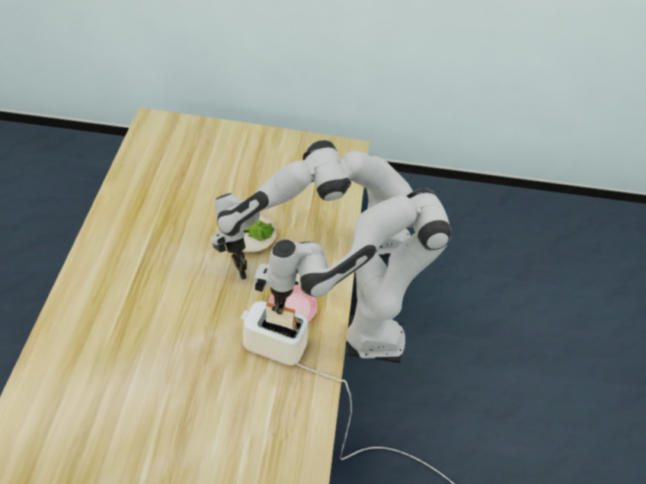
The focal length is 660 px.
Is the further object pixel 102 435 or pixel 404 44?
pixel 404 44

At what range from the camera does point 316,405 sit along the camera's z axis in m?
2.361

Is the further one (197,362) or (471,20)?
(471,20)

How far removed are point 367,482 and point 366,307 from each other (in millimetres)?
1066

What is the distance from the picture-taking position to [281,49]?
3632mm

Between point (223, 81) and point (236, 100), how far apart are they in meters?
0.148

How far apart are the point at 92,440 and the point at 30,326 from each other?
1311 millimetres

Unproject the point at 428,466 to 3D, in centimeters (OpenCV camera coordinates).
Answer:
(48.4, 103.0, 300.2)

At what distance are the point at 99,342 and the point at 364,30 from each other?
6.832 feet

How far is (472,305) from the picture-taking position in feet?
11.825

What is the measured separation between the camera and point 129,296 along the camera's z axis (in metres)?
2.594

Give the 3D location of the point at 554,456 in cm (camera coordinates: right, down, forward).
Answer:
(109.8, 101.9, 308.4)

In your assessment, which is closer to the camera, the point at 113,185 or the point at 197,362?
the point at 197,362

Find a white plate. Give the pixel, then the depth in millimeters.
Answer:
[251,243], 2804 millimeters

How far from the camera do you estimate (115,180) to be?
297.4 centimetres

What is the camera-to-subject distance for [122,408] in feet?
7.546

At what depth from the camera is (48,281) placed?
11.438 feet

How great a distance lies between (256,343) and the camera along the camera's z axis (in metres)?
2.414
